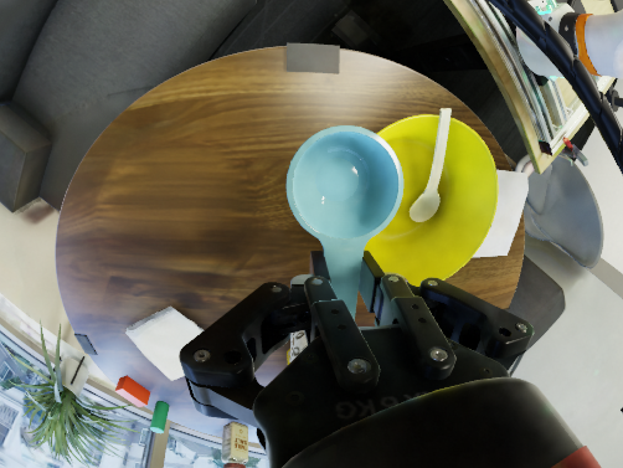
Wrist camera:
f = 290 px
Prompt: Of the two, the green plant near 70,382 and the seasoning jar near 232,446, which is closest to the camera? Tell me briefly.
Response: The closer one is the seasoning jar.

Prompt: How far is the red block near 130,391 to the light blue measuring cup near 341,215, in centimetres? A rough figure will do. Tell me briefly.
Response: Around 48 cm.

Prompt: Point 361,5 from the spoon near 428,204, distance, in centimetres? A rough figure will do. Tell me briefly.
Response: The distance is about 123 cm.

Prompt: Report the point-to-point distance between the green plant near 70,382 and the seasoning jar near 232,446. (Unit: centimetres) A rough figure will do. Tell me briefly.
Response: Looks like 54 cm.

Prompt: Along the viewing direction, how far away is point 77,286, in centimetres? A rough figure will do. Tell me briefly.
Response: I'd say 30 cm.

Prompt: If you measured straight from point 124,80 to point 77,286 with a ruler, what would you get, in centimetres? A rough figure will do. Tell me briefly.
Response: 76 cm

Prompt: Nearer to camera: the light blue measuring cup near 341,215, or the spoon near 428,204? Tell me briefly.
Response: I'd say the light blue measuring cup.

